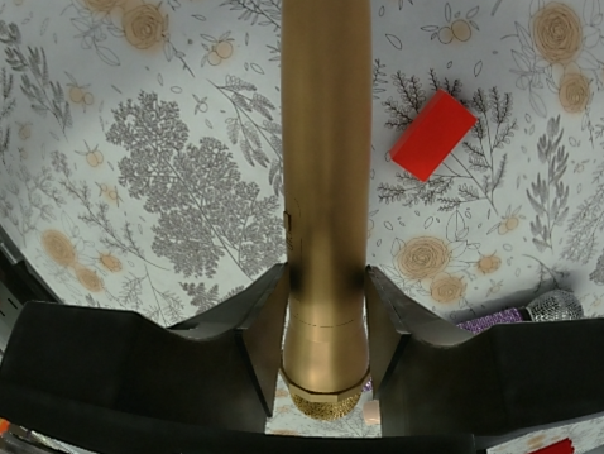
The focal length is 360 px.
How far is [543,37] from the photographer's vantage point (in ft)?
0.517

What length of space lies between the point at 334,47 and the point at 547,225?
220 mm

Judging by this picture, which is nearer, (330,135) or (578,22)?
(330,135)

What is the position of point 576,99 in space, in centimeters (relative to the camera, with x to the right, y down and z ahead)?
(17.5, -8.7, 17.4)

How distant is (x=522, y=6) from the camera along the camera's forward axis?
0.151 meters

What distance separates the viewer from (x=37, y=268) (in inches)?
11.16

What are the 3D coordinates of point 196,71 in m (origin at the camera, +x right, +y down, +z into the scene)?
(-0.061, -0.090, 0.189)

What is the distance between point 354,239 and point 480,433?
4.02 inches

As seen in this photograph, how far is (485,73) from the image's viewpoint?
0.578 ft

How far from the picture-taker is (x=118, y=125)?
20.8cm

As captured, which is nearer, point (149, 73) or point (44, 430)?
point (44, 430)

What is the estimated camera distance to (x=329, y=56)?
0.105 metres

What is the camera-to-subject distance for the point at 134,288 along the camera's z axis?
11.24 inches

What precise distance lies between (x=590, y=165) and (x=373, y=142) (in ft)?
0.535

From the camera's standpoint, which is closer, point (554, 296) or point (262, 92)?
point (262, 92)

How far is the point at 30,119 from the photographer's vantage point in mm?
204

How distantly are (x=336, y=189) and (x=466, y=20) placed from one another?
0.134 metres
